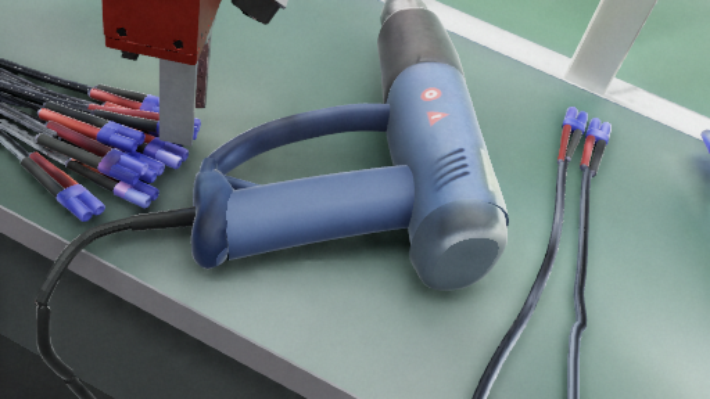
Camera distance of the heat gun cord at (40, 335)?
Approx. 0.381 metres
Along the viewing direction, how far away is the blue heat gun at (425, 155)?
Approx. 0.428 metres
What distance separates the connector cable at (153, 118) from the camera?
Approx. 0.467 metres
Which is nearer in depth, the spot at pixel (194, 143) or the spot at pixel (64, 313)?
The spot at pixel (194, 143)
how far is the blue heat gun at (425, 155) from the heat gun cord at (40, 335) in real life
Approx. 0.237 metres
Along the viewing direction, how far away is the spot at pixel (175, 355)?
Approx. 1.201 metres
how far away is the spot at pixel (473, 316) from the camera in this shot
Approx. 0.430 metres
I need the actual distance from the spot at pixel (473, 316) to the connector cable at (153, 118), not the on-screen one.
Approx. 0.242 metres
